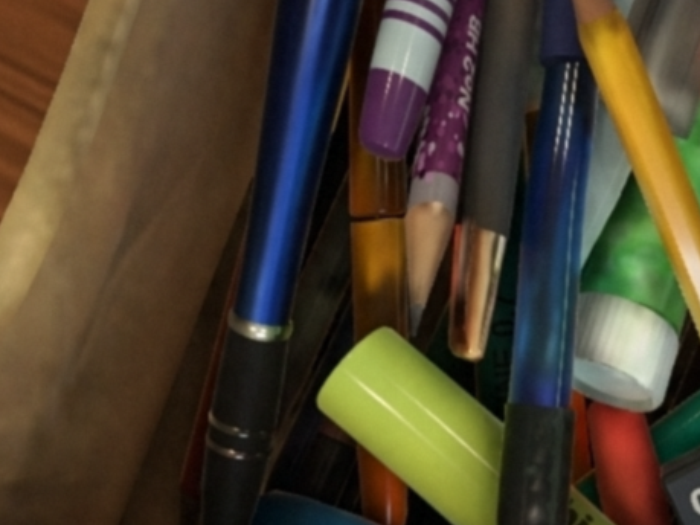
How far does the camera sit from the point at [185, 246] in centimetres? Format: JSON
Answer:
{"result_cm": 24.9}
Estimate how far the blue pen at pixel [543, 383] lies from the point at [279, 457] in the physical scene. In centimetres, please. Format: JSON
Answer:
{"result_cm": 6.8}
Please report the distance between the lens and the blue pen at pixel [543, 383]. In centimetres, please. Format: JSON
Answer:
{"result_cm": 20.9}
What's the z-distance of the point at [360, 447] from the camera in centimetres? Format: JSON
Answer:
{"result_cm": 24.3}
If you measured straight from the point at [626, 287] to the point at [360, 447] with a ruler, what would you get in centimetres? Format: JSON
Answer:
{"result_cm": 5.4}
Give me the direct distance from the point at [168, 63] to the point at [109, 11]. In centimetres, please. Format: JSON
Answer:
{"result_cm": 2.8}
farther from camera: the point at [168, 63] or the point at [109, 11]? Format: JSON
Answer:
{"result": "point at [168, 63]"}
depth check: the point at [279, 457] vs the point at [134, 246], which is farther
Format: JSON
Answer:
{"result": "point at [279, 457]"}
